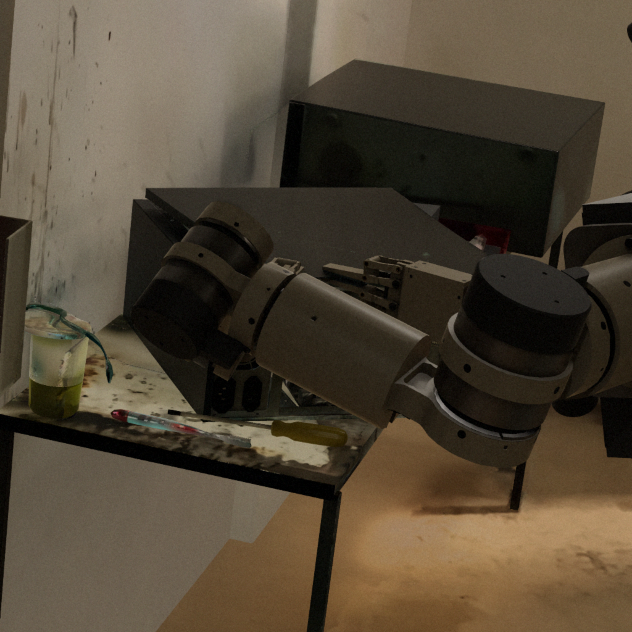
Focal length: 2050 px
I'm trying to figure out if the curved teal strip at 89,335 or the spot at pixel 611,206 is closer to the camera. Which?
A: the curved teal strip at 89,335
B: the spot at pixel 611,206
B

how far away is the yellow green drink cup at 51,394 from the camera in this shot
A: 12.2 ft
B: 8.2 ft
B

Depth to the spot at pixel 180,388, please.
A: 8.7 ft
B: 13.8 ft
A

